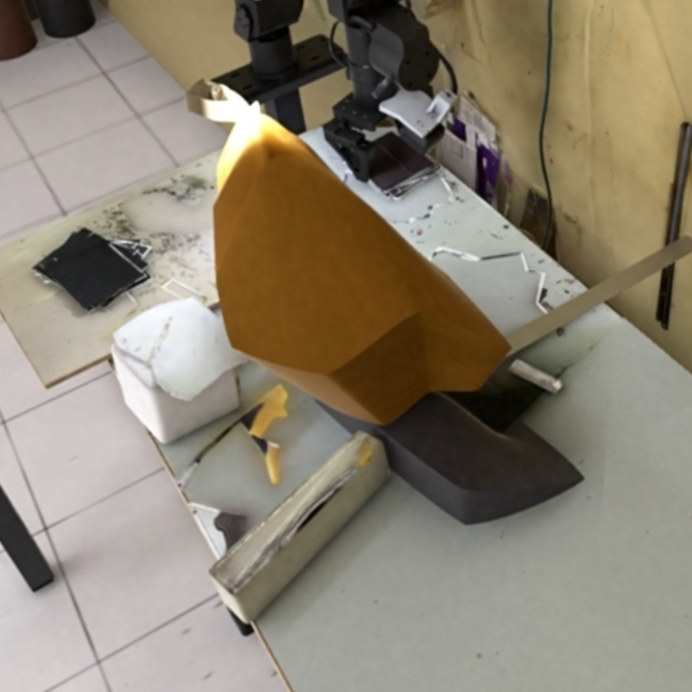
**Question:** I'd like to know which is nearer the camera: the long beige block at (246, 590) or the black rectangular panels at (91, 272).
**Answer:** long beige block

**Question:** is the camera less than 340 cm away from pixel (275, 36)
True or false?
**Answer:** true

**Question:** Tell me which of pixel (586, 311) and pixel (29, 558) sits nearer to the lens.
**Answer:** pixel (586, 311)

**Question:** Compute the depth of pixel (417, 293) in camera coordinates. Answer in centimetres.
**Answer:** 88.1

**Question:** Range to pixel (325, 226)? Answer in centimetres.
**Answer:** 90.0

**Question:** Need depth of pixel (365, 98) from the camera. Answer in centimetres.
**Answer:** 120.8

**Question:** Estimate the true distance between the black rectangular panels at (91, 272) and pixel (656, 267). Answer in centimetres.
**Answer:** 63.8

